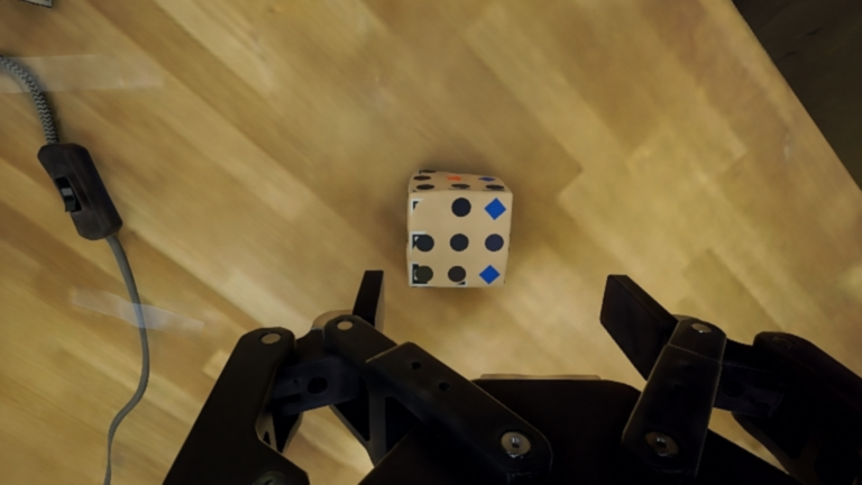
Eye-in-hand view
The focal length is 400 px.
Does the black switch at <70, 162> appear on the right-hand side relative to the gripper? no
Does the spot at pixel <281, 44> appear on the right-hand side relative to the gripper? no
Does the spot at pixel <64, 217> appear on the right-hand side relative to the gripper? no
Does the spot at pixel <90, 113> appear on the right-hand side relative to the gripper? no
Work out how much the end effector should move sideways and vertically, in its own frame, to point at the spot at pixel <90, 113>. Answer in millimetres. left: 234 mm / up: 63 mm
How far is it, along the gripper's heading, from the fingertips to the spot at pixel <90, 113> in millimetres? ~108 mm
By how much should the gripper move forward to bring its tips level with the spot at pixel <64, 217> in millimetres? ~108 mm
